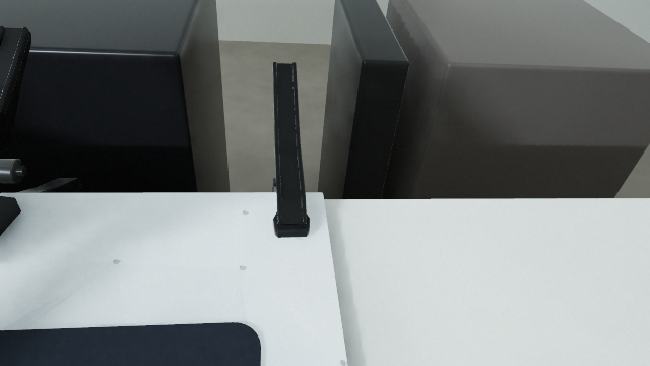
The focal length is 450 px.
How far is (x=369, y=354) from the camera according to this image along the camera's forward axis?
0.765 feet

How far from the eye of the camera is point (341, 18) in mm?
926

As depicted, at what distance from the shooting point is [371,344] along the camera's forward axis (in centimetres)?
23.8

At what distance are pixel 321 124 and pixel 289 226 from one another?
4.965ft

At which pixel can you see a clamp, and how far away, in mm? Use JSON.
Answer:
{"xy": [296, 208], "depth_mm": 283}

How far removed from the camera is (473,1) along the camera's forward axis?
99.7 cm

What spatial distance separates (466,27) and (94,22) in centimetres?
64.0

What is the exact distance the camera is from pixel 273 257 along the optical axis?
268 mm

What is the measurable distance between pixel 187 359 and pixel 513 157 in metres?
0.80

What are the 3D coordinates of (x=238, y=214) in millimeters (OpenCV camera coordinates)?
(-56, 20, 294)

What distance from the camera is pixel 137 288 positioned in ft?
0.80

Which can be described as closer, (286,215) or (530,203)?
(286,215)

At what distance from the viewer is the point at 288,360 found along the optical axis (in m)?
0.22

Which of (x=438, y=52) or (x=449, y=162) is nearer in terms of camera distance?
(x=438, y=52)

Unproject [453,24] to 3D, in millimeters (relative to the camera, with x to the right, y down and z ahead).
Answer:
(247, -304, 875)

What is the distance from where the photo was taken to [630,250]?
12.08 inches

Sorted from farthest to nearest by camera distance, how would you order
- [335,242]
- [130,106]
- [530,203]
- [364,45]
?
[364,45]
[130,106]
[530,203]
[335,242]

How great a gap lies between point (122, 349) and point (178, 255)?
6.2 centimetres
